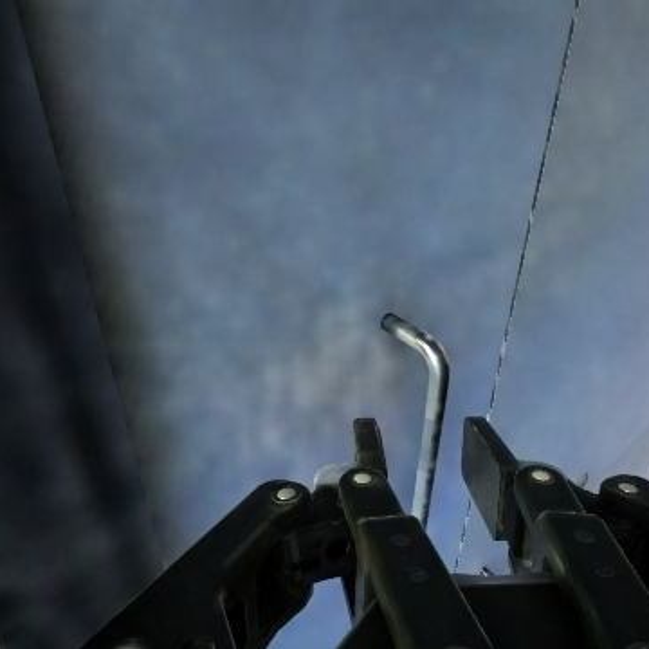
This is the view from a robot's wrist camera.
Operator: so is the surface at (559, 298) left of the tool tip or what
Format: JSON
Robot: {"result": false}
Operator: How far are the pincers' tips from the surface at (493, 20) (m)? Format: JSON
Robot: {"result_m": 0.13}
Operator: From the hand camera, give the surface at (559, 298)'s vertical offset from the gripper centerline. In m, please. Format: JSON Positive means up.
Robot: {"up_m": 0.03}
